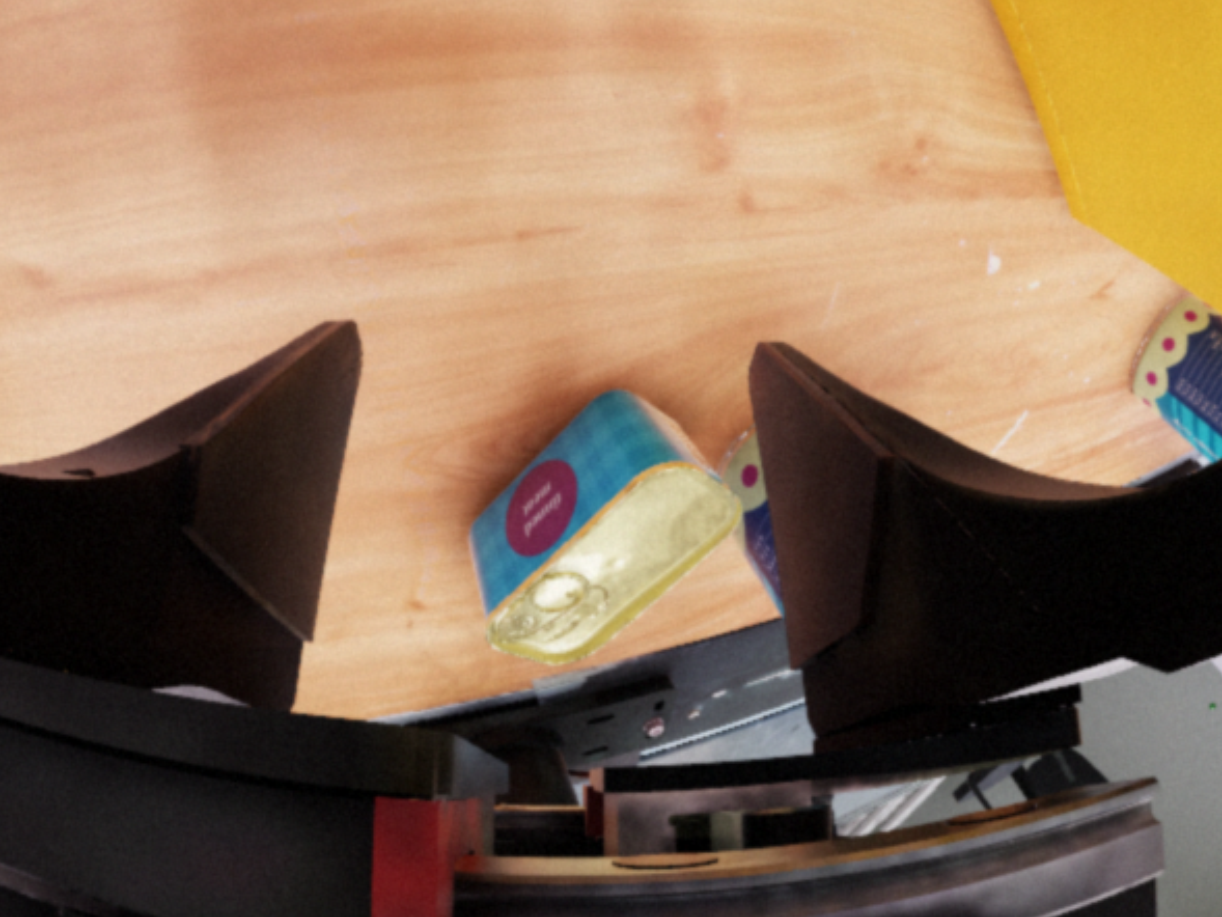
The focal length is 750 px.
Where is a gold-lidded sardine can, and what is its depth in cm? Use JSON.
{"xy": [559, 515], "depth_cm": 24.5}
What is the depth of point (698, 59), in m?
0.207
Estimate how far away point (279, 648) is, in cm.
11.3
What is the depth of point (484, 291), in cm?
23.0
